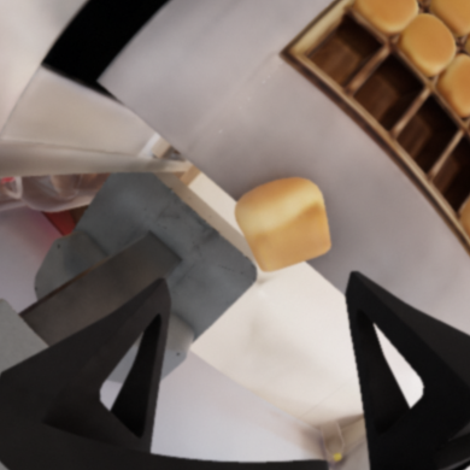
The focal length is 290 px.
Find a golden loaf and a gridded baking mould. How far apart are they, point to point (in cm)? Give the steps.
Golden loaf: at (288, 221), depth ~ 16.9 cm
Gridded baking mould: at (353, 64), depth ~ 22.5 cm
Gap in the image plane ~ 15.6 cm
Depth gap = 22.5 - 16.9 = 5.6 cm
Straight-line distance = sqrt(gap in the image plane**2 + depth gap**2) = sqrt(15.6**2 + 5.6**2) = 16.6 cm
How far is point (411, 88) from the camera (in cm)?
20.8
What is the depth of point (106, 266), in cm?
49.1
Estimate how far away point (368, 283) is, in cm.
9.3
